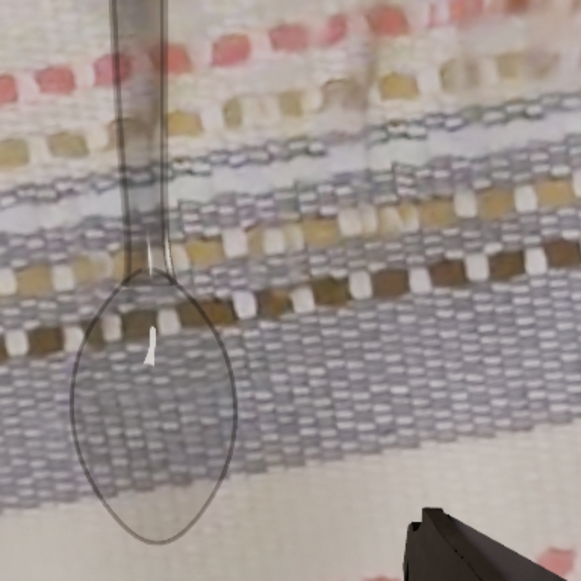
Need the left-right offset of the clear plastic spoon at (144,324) wrt the fingertips. In cm, please.
Left by 1.2 cm
Measured only along the gripper's pointing direction, how far away from the fingertips is the clear plastic spoon in cm?
About 8.3 cm
